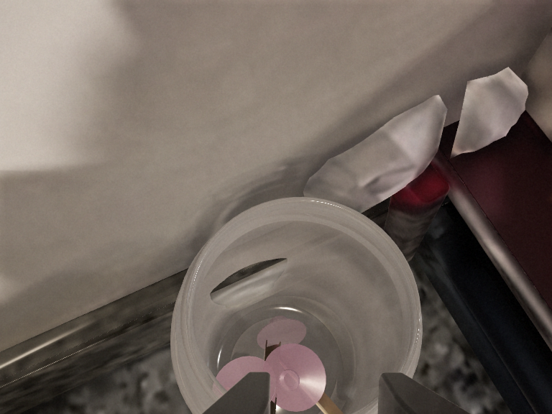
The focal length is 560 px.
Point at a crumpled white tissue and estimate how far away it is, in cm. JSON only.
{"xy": [416, 139], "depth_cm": 19.9}
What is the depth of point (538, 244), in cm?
19.4
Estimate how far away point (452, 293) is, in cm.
26.7
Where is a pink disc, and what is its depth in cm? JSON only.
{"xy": [300, 364], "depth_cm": 24.9}
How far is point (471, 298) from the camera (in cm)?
26.0
